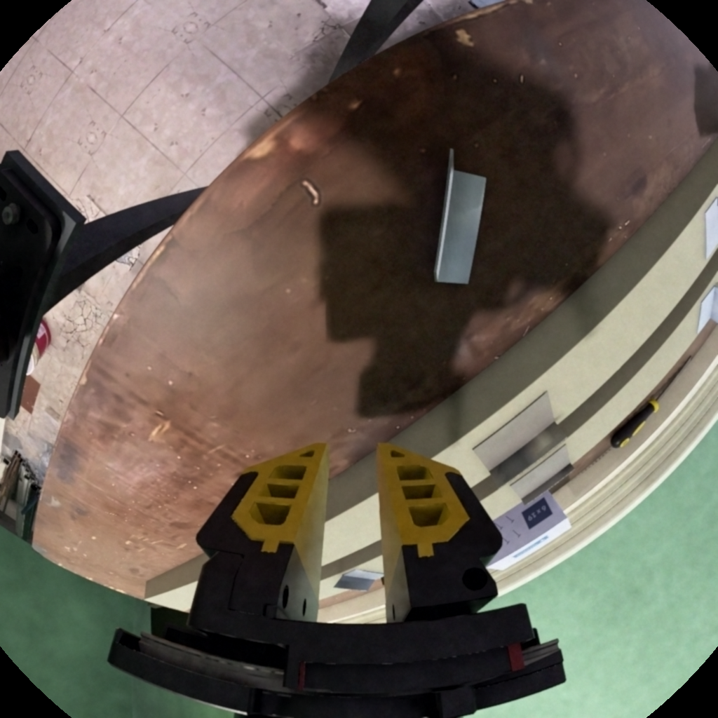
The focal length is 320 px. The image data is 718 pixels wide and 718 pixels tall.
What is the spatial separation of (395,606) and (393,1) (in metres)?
0.505

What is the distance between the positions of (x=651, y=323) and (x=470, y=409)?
187 mm

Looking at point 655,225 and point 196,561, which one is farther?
point 196,561

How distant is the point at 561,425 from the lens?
0.259 m

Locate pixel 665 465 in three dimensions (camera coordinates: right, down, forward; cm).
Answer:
(50.9, 17.8, 32.9)

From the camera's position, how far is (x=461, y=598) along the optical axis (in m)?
0.052

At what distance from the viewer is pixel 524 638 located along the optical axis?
1.49 inches

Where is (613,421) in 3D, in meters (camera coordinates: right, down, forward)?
(0.278, 0.068, 0.263)

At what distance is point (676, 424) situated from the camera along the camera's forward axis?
0.345 metres

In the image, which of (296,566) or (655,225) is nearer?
(296,566)

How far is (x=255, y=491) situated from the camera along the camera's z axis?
0.086 m

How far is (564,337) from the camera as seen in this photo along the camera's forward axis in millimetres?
188

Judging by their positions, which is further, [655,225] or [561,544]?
[561,544]

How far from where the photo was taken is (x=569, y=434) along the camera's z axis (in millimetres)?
248

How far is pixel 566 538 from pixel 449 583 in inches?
20.73

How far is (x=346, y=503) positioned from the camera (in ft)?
0.763

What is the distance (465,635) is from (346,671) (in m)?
0.023
